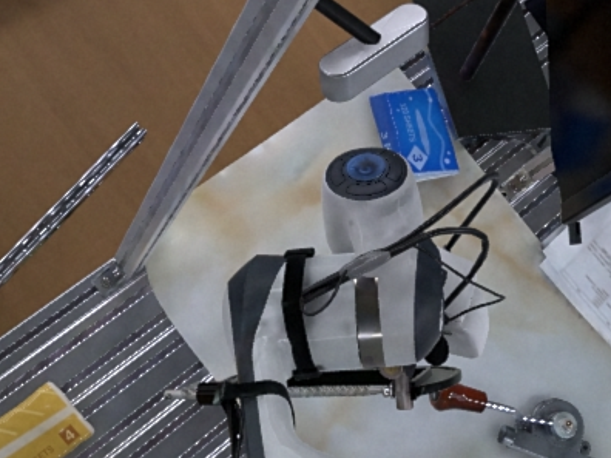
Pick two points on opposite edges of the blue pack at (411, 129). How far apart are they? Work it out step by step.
Physical size ≈ 12.9 cm
Edges: (400, 91), (427, 178)
Size in the image = √((427 − 400)² + (178 − 91)²) = 91 px
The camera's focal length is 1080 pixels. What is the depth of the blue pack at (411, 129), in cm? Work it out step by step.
Distance = focal length × physical size ÷ size in the image = 1080 × 12.9 ÷ 91 = 153.1 cm
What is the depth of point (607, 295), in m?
1.59
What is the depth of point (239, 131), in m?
2.30
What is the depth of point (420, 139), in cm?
152.0
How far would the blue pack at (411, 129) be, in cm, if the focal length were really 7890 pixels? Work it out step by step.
Distance = focal length × physical size ÷ size in the image = 7890 × 12.9 ÷ 91 = 1118.5 cm
